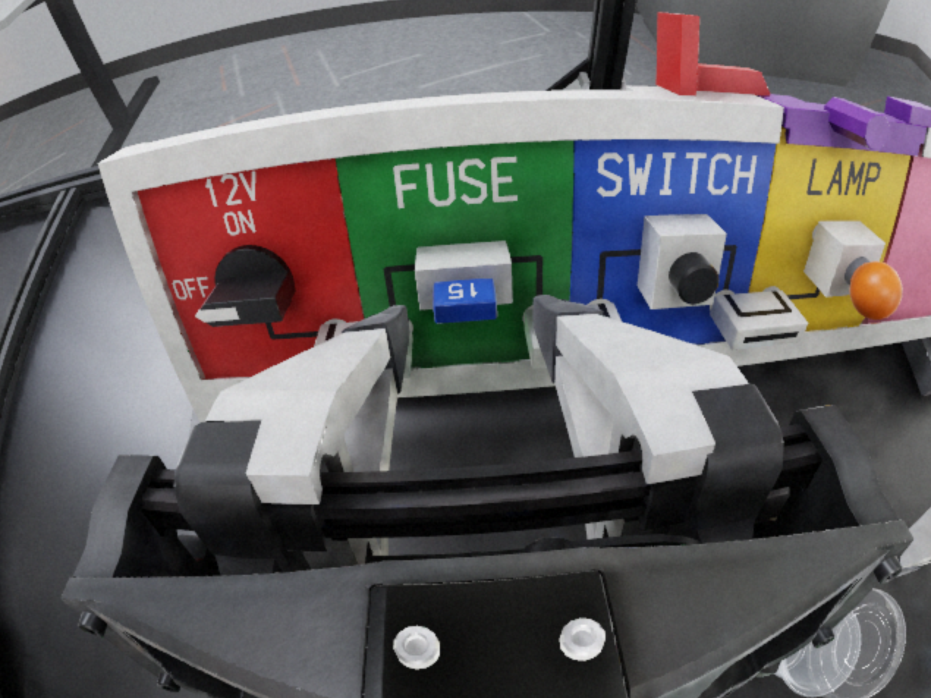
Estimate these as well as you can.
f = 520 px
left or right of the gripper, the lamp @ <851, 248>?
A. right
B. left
A. right

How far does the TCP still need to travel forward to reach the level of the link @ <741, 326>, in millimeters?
7 mm

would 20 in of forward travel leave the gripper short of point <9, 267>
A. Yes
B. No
B. No

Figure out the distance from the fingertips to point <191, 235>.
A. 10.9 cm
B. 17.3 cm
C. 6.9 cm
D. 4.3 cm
A. 10.9 cm

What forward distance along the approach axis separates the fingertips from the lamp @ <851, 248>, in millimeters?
8 mm

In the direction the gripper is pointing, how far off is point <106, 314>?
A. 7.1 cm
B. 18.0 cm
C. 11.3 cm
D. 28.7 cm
C. 11.3 cm

